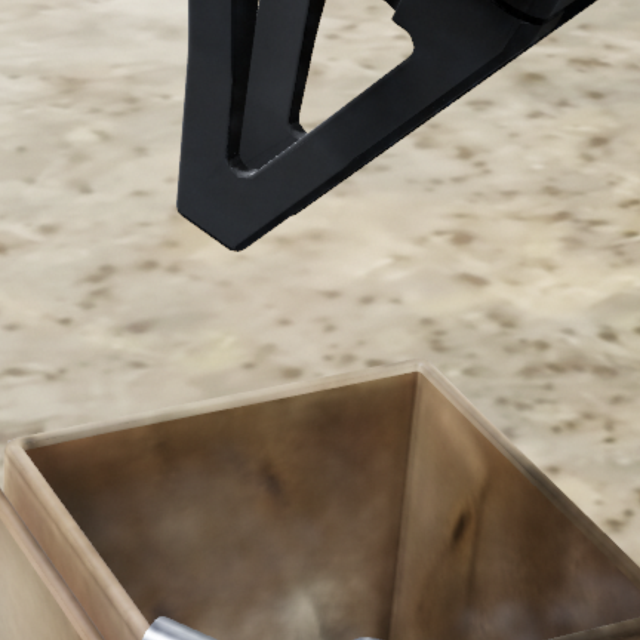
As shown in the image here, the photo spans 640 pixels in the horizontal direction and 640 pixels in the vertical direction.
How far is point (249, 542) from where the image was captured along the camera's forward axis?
0.59m

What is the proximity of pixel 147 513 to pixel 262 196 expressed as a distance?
0.17 m

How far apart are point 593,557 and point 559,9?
0.595ft

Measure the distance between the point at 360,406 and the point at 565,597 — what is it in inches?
2.91

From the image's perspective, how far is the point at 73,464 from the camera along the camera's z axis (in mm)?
554

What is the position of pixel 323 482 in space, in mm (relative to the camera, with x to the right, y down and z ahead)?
(1, 40, 593)

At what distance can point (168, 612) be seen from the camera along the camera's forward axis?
1.935 ft

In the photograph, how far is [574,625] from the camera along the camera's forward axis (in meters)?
0.55

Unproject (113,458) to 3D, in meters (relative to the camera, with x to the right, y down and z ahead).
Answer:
(-0.049, 0.033, 0.559)

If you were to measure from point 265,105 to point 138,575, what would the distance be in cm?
17.1

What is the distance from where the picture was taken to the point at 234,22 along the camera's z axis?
0.41 meters

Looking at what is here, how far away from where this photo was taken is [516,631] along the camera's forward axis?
570 mm

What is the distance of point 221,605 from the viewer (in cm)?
59.7

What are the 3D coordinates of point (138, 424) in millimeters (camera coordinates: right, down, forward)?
(-43, 25, 557)

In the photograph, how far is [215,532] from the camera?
1.917 feet

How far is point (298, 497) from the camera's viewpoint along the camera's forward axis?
0.59m
